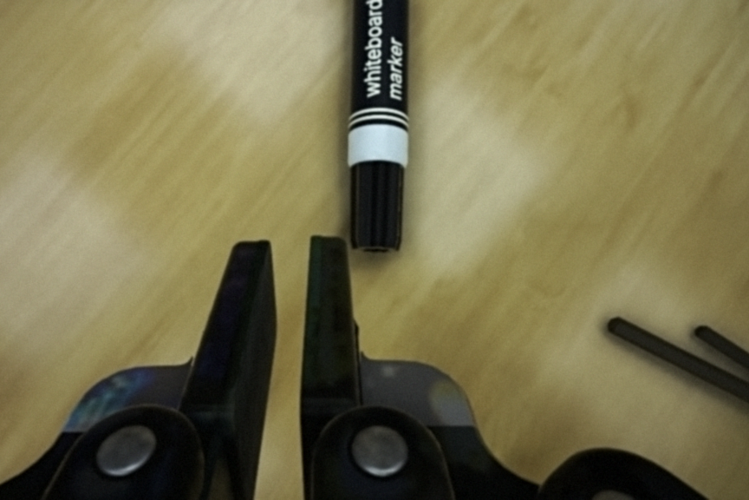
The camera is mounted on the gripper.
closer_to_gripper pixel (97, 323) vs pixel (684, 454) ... Pixel (97, 323)
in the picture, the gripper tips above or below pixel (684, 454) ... Above
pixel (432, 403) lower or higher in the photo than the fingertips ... Lower
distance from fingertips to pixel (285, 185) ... 3.0 inches
